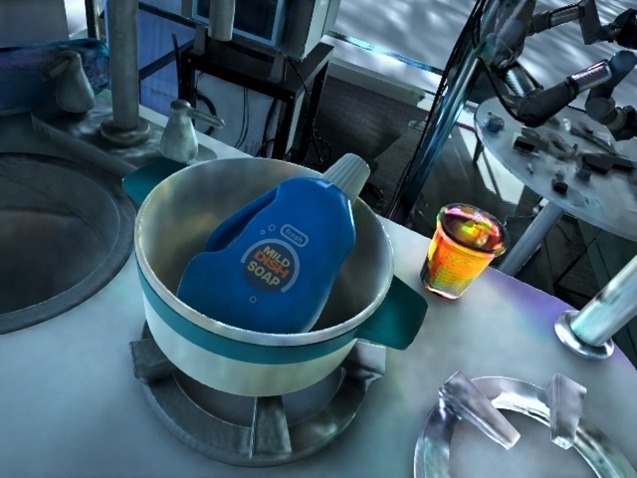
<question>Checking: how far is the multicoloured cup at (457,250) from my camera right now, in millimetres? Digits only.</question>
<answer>301</answer>
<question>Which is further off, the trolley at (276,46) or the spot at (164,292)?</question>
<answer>trolley at (276,46)</answer>
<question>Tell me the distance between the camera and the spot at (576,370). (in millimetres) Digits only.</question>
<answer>314</answer>
